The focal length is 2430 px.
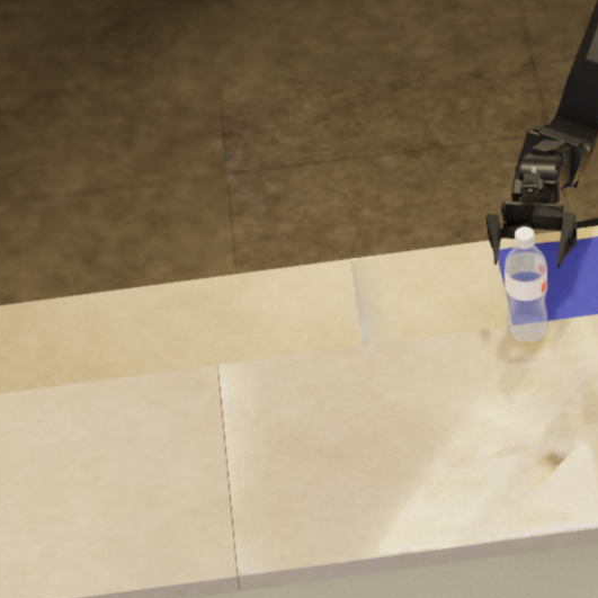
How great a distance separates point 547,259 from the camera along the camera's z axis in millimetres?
4487

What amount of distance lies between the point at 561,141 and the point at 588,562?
0.758 metres

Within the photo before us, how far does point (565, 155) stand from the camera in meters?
4.163

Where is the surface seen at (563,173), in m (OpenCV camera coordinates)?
(0.452, -0.214, 4.152)

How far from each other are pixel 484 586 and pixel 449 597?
0.199 ft

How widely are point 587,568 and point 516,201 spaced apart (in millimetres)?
614

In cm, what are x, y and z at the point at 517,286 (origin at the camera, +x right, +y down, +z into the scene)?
(35.5, -2.0, 394.8)

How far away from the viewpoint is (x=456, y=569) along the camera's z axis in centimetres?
390.2

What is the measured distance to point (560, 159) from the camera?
4.099 m

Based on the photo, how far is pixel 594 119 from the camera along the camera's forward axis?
4.365 metres

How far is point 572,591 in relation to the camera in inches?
156.27

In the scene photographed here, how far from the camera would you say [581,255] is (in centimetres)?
448.5

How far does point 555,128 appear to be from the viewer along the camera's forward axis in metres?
4.329

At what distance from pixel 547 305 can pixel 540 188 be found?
1.487 feet
